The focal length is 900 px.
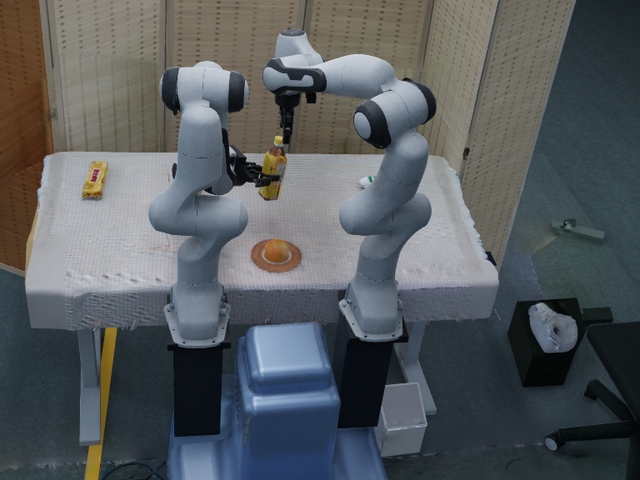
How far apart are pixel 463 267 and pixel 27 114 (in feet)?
5.25

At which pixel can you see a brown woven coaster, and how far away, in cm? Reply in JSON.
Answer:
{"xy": [255, 250], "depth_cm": 280.3}

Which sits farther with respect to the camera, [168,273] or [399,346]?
[399,346]

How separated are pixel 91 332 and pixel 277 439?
3.096 ft

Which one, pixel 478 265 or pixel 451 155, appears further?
pixel 451 155

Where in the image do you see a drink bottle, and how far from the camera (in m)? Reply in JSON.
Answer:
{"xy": [271, 165], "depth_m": 2.786}

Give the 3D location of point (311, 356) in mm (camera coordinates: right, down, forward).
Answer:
(-24, 315, 2446)

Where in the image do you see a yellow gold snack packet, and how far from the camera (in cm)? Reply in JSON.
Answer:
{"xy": [88, 189], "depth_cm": 292.9}

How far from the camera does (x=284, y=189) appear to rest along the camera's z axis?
308.8 cm

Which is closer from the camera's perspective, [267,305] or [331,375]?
[331,375]

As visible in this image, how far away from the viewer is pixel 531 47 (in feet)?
10.38

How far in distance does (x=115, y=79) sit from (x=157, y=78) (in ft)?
0.71

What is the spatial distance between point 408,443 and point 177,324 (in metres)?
1.09

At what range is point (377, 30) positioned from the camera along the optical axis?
3.43 meters

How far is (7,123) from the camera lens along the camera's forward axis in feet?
10.56

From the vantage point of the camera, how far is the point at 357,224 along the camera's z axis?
7.765ft

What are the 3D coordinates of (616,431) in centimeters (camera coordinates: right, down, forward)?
(104.6, 67.5, 318.5)

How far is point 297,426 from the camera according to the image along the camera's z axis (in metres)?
2.45

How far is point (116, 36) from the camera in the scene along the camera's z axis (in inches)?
123.73

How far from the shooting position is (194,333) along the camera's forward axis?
243.2 centimetres
